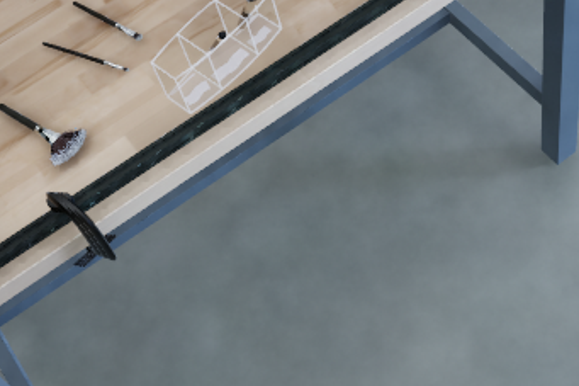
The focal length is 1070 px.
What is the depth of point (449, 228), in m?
2.118
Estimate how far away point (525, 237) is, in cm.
208.0
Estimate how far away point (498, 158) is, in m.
2.184
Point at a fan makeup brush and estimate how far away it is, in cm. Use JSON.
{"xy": [63, 147], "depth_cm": 140.0}
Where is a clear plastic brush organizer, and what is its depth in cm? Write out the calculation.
Position in the image: (180, 62)
Edge pixels: (191, 17), (244, 70)
Apparent size = √((244 − 191)² + (70 − 17)²) = 75 px
Real size ≈ 9.7 cm
Depth = focal length × real size / apparent size = 1070 × 9.7 / 75 = 138.4 cm
